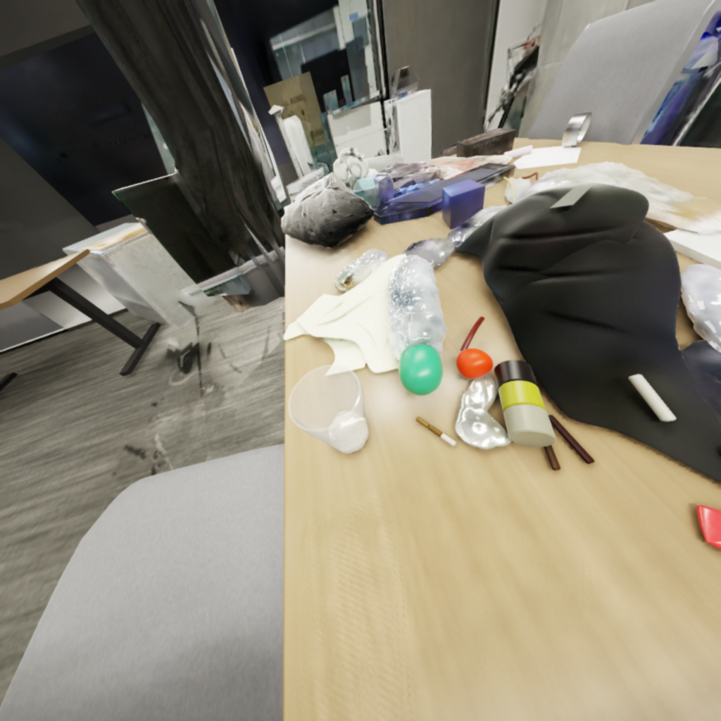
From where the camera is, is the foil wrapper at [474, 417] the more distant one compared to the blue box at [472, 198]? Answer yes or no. No
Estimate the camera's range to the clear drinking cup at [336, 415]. Relative to the camera, the clear drinking cup at [336, 415] sits at a depth of 331 mm.
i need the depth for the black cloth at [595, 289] The distance from the camera to the black cloth at [595, 289] is 305 mm.
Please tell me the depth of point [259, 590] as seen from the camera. Point [259, 590] has a depth from the camera of 364 mm.
